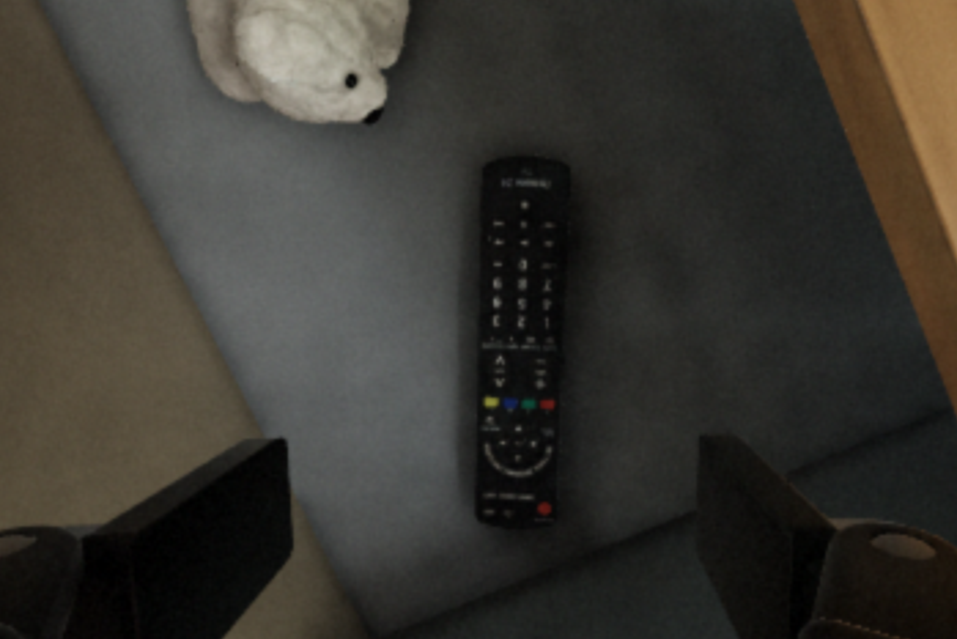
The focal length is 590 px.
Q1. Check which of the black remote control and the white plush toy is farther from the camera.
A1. black remote control

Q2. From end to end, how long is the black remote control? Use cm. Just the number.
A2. 21.2

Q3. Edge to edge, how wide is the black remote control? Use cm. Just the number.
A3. 4.9

